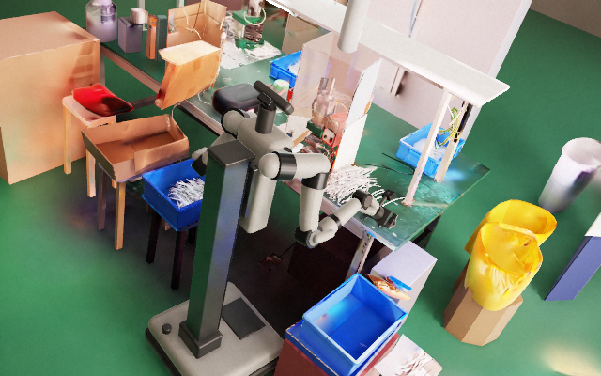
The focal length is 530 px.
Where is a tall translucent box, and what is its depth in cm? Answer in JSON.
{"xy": [350, 73], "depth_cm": 226.2}
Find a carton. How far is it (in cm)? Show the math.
Location: (463, 326)
Opposite edges: (452, 296), (505, 326)
Size in the image = √((505 - 452)² + (326 - 296)²) = 61 px
Real size ≈ 32.2 cm
Distance = focal length · real size / size in the image = 530 · 32.2 / 61 = 279.8 cm
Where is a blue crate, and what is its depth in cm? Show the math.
Location: (362, 286)
Opposite edges: (325, 297), (377, 347)
Size in the image = √((377 - 325)² + (347 - 297)²) = 72 px
Real size ≈ 30.6 cm
Distance = focal length · real size / size in the image = 530 · 30.6 / 72 = 225.2 cm
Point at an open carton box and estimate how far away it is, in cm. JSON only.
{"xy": [106, 149], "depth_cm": 265.6}
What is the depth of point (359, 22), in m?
2.25
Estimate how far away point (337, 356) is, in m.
2.14
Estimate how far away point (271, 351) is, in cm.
240.1
